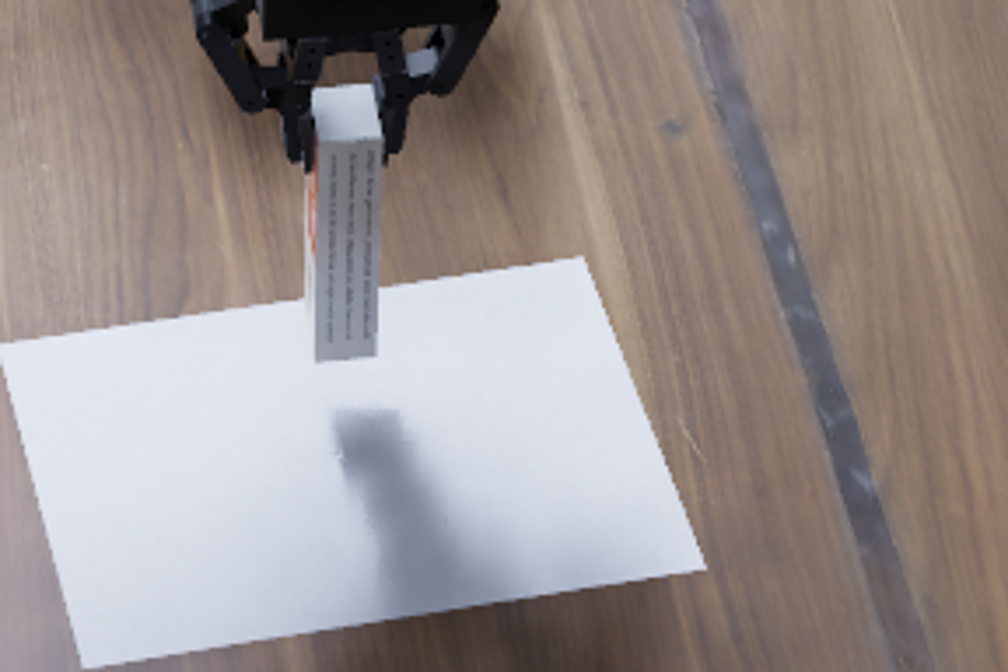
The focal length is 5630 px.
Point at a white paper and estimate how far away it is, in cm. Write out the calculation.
Position in the image: (449, 495)
Edges: (38, 507), (643, 410)
Span in the image = √((643 - 38)² + (507 - 410)²) = 613 px
True span ≈ 28.0 cm
Distance = focal length · true span / span in the image = 5630 · 28.0 / 613 = 257.2 cm
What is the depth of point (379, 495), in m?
2.519
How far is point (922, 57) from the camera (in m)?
2.778
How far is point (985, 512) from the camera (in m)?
2.517
